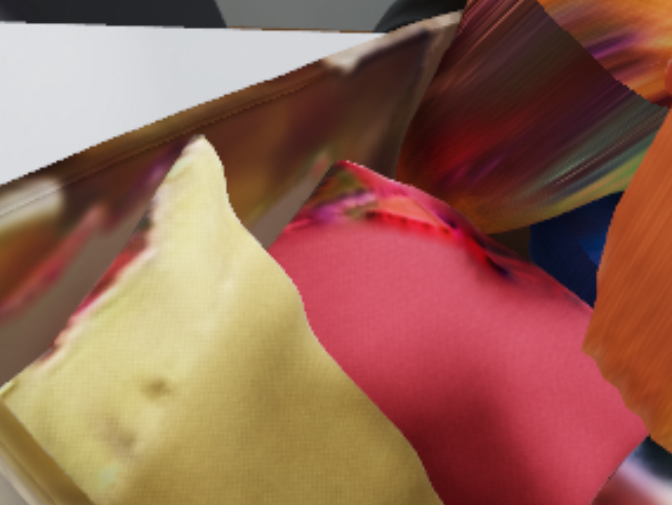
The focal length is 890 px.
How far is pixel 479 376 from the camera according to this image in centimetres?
19.6

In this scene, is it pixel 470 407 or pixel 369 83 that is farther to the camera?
pixel 369 83

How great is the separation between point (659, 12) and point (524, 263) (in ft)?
0.242

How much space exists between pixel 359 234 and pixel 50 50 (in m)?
0.133

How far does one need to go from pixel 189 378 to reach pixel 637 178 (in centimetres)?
7.0

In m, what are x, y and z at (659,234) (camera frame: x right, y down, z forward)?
(0.039, -0.002, 0.109)

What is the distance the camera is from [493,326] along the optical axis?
0.676ft

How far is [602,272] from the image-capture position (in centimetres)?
11.9

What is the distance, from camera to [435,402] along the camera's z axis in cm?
18.7

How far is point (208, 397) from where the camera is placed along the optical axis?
0.135 m

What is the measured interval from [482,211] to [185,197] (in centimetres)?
10.1

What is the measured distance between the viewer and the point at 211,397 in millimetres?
135

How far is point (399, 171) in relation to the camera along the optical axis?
0.822 feet

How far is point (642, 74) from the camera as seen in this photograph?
7.24 inches

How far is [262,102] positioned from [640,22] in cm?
7.8

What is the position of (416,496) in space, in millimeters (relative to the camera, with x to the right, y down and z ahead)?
(13, 41, 148)

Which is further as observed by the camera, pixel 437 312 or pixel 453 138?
pixel 453 138

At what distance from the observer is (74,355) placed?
139 millimetres

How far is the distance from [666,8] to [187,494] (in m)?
0.130

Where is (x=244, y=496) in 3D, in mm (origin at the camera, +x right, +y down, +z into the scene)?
(-14, 37, 135)
